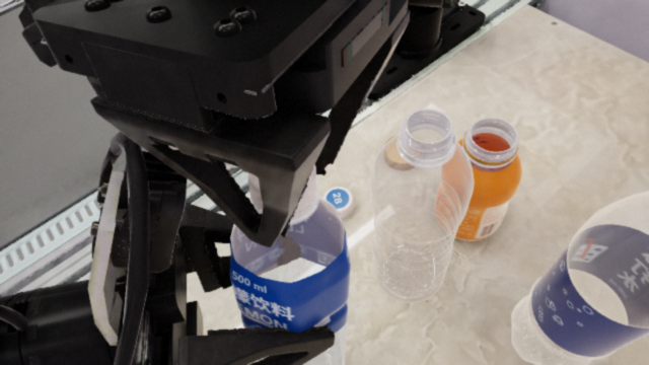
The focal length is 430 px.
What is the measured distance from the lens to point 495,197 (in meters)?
0.332

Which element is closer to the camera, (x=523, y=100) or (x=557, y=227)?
(x=557, y=227)

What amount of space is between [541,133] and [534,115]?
0.085ft

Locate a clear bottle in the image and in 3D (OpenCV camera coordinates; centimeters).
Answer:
(437, 186), at (6.2, 0.2, 23.5)

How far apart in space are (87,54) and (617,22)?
648 millimetres

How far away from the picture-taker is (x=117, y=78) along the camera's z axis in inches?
3.95

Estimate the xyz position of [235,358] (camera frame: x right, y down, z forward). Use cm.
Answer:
(-4.1, 8.1, 19.9)

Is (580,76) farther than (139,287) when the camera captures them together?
Yes

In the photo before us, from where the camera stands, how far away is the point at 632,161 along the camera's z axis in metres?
0.430

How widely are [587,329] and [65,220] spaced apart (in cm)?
48.7

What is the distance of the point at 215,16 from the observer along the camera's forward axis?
9.6 centimetres

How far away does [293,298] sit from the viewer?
20.0 cm

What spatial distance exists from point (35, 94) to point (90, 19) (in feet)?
1.959

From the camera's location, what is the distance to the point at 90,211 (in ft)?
1.554

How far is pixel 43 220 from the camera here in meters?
0.466

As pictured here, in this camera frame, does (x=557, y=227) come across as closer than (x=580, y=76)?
Yes

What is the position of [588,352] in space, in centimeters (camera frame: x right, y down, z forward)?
(16.3, 10.5, 26.6)

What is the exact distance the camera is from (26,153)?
1.720 feet
